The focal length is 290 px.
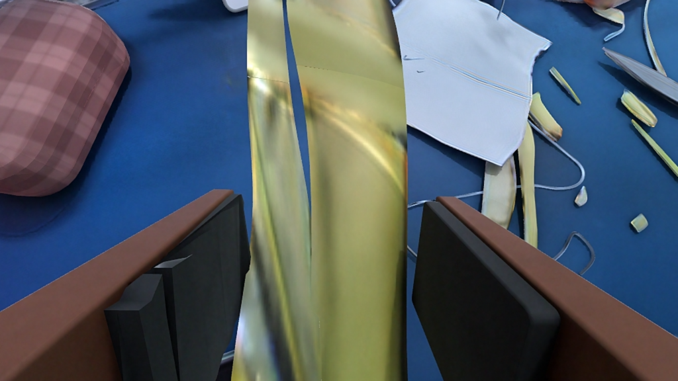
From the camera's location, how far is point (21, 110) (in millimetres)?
179

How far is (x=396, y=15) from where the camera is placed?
278 mm

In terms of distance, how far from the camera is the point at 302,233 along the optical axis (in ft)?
0.22

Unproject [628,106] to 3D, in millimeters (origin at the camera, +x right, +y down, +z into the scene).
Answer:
(262, -76, 261)

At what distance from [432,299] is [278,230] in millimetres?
36

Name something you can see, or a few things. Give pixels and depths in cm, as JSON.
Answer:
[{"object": "thick leaf stub", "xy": [535, 106], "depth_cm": 25.4}, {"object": "palm leaf", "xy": [343, 305], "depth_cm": 6.1}]

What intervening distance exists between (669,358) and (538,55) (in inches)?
12.97

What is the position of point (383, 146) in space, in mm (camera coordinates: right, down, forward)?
(12, -11, 75)

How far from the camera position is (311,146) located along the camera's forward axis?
0.07 m

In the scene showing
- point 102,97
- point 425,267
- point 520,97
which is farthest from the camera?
point 520,97

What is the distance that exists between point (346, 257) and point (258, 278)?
0.064 ft

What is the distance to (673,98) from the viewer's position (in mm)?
260

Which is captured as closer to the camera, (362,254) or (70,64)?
(362,254)

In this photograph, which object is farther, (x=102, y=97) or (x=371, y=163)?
(x=102, y=97)

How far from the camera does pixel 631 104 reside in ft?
0.85

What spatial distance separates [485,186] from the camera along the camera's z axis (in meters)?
0.23

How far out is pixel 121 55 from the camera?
0.23m

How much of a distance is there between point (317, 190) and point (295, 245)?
0.01 m
